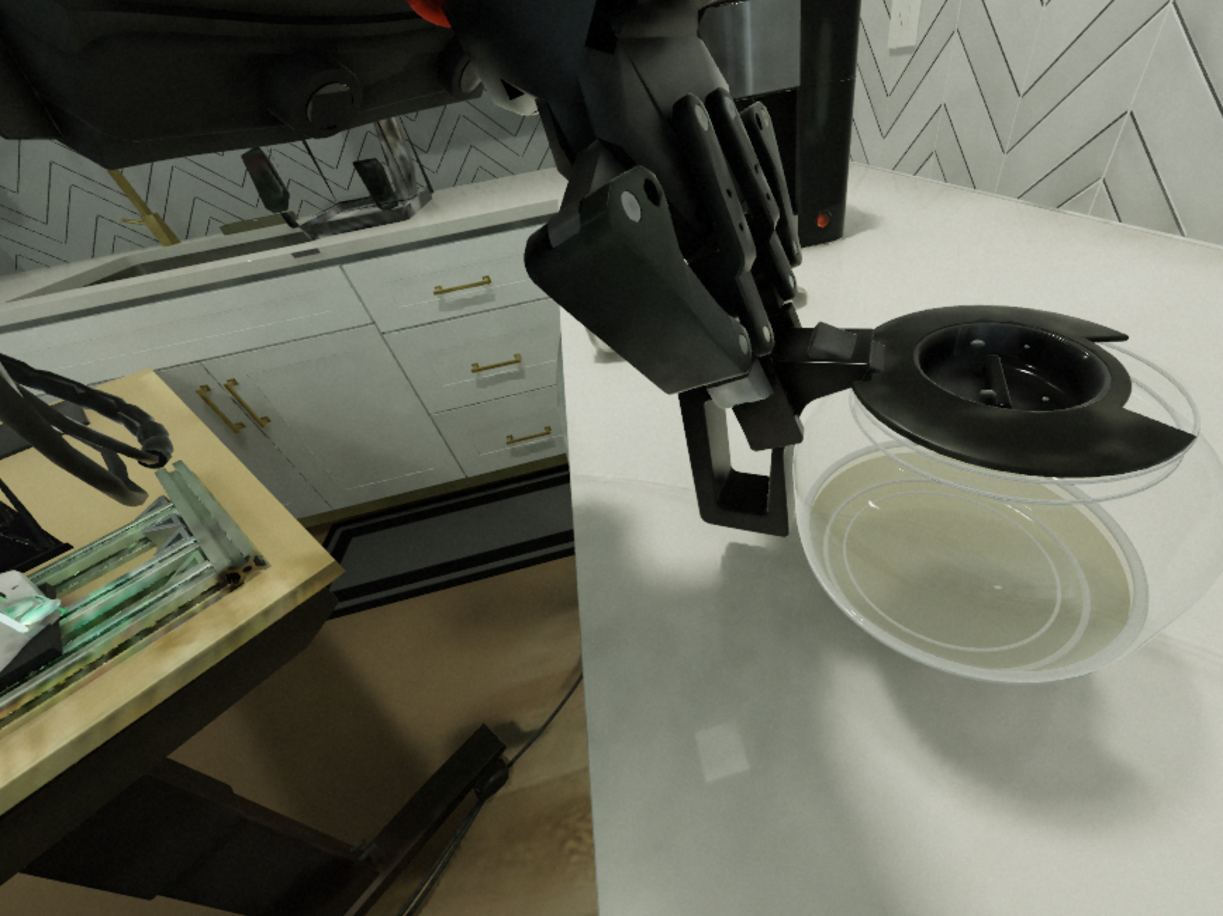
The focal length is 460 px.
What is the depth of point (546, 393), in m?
1.492
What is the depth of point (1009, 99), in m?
0.610
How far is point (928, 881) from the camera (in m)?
0.144
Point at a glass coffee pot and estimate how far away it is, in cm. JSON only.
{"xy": [970, 449], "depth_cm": 11.7}
